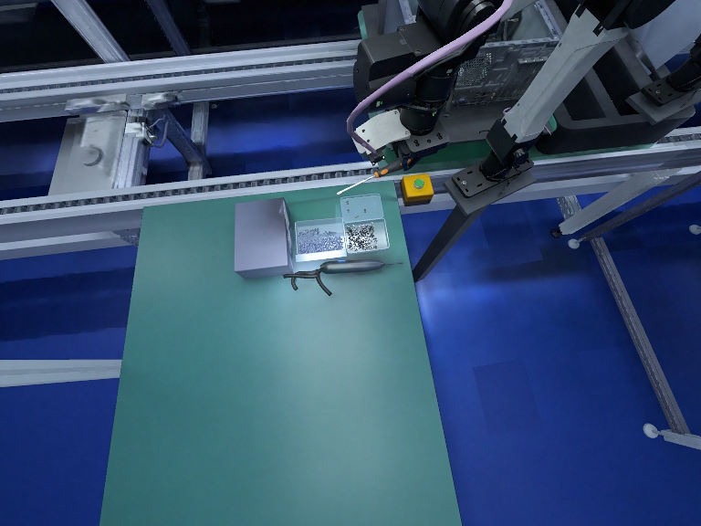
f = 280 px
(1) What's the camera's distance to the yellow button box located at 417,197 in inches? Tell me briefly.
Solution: 31.6 inches, roughly.
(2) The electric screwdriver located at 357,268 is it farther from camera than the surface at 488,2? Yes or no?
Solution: yes
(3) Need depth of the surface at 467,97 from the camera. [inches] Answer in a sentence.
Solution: That's 30.1 inches.
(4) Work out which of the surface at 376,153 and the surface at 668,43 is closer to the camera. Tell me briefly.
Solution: Closer: the surface at 376,153
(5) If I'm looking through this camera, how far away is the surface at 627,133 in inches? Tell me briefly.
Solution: Close to 32.0 inches.
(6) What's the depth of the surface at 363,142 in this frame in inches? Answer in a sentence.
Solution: The surface at 363,142 sits about 14.8 inches away.
